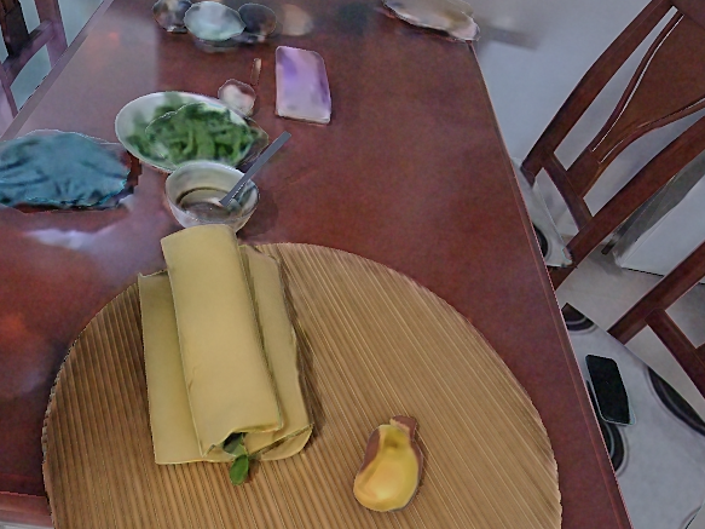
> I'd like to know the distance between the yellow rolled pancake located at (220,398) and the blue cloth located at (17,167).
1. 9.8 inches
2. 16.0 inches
2
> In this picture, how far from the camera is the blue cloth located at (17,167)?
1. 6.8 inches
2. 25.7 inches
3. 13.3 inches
2
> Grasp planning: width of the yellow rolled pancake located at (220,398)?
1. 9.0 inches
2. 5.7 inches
2
